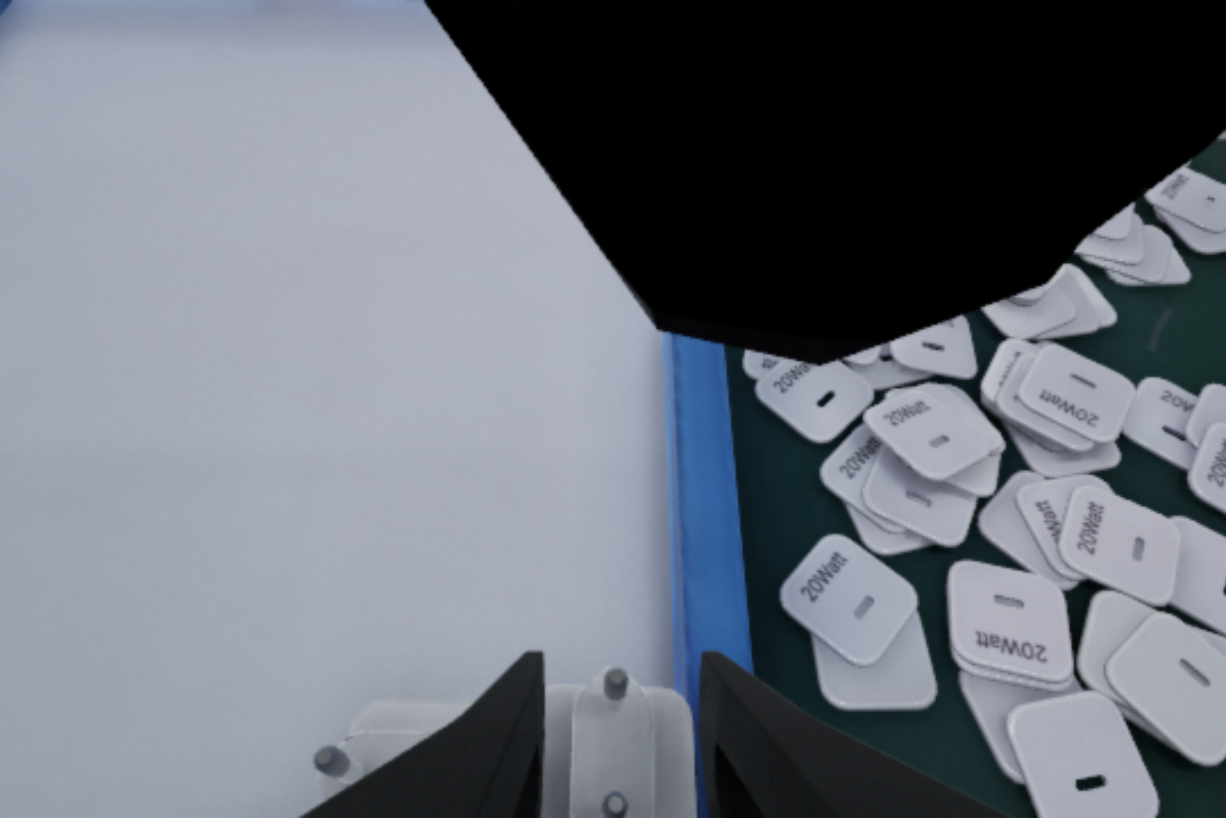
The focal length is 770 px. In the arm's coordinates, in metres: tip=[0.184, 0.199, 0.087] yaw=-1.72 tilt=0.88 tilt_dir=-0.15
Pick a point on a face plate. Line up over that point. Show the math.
Face plate: at (1163, 396)
Where the gripper would land: (620, 693)
Error right in the picture ≈ 0.189 m
Error up in the picture ≈ 0.113 m
Picture right, in the arm's axes = (cos(yaw), sin(yaw)) = (cos(-1.72), sin(-1.72)) = (-0.149, -0.989)
Picture up, in the arm's axes = (-sin(yaw), cos(yaw)) = (0.989, -0.149)
Move = error right · picture right + error up · picture up = 0.189 · (-0.149, -0.989) + 0.113 · (0.989, -0.149) = (0.084, -0.204) m
Goal = tip + move = (0.184, 0.199) + (0.084, -0.204) = (0.268, -0.005) m
Distance to move = √(0.084² + (-0.204)²) = 0.221 m
Lined up already (within 0.02 m)? 0.221 ≥ 0.02, so no
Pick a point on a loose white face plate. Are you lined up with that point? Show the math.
Loose white face plate: at (1054, 744)
Where the gripper would land: (620, 693)
Error right in the picture ≈ 0.114 m
Error up in the picture ≈ 0.005 m (measured parallel to the ground, though from here the point appears below the landing spot)
Picture right, in the arm's axes = (cos(yaw), sin(yaw)) = (cos(-1.72), sin(-1.72)) = (-0.149, -0.989)
Picture up, in the arm's axes = (-sin(yaw), cos(yaw)) = (0.989, -0.149)
Move = error right · picture right + error up · picture up = 0.114 · (-0.149, -0.989) + 0.005 · (0.989, -0.149) = (-0.012, -0.113) m
Goal = tip + move = (0.184, 0.199) + (-0.012, -0.113) = (0.172, 0.086) m
Distance to move = √((-0.012)² + (-0.113)²) = 0.114 m
Lined up (within 0.02 m)? 0.114 ≥ 0.02, so no
